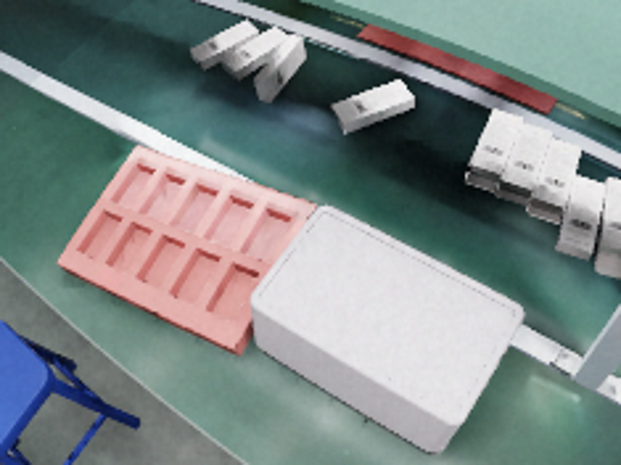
How much farther the tray at <170, 262> is than the bin at <376, 344> from the camera: 9 inches.
Along the camera's viewing axis, the spot at <601, 186> is 40 inches out.
Looking through the camera, the spot at <614, 112> is about 21 inches away.
Of the two, the metal rail at <617, 159> and the spot at <48, 188>, the one nearest the camera is the metal rail at <617, 159>.
From the lens, the white box at <585, 199> is about 39 inches away.
Of the spot at <469, 421> and the spot at <619, 27>, the more remote from the camera is the spot at <469, 421>.
The Euclidean distance from the white box at <585, 199> to the metal rail at <617, 159> measures 6 inches.
